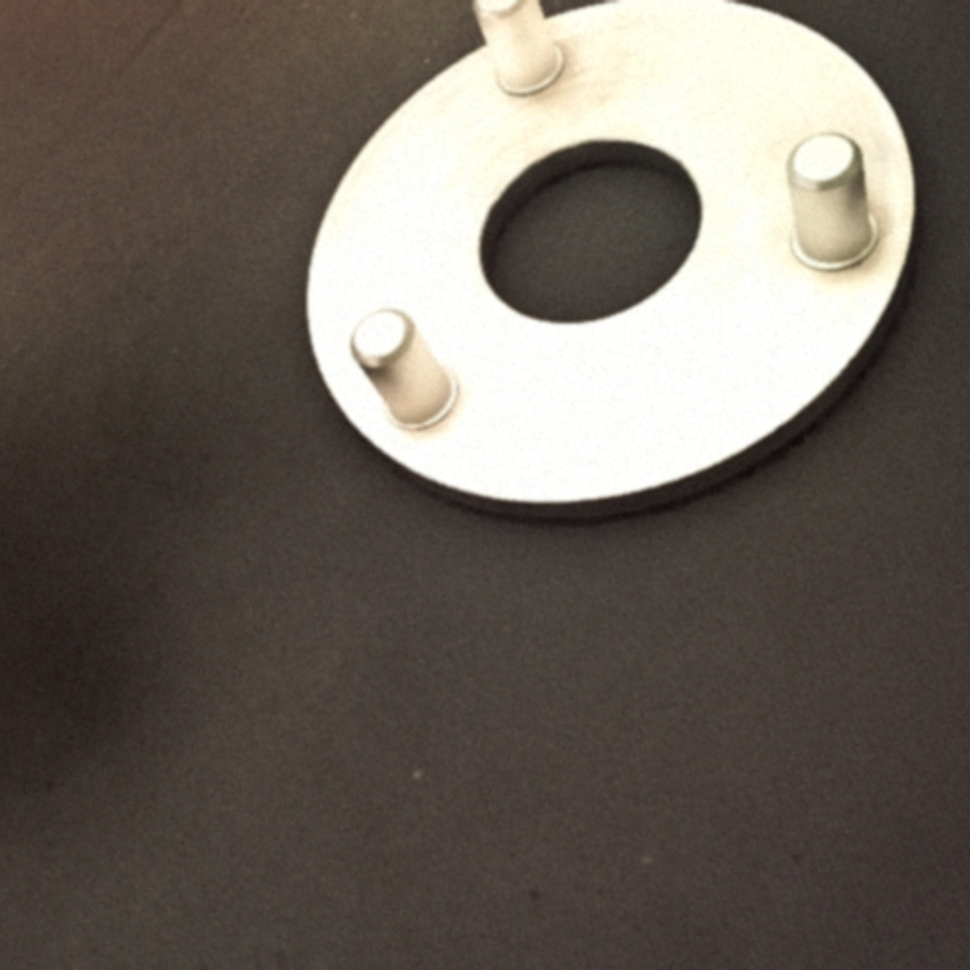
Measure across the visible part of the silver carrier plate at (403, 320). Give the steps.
Real size ≈ 13.6 cm
Edge pixels: (311, 258), (911, 258)
Size in the image = 911 − 311 = 600 px
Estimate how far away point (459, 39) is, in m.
0.359
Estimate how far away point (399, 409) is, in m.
0.292
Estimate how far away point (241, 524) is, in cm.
31.2
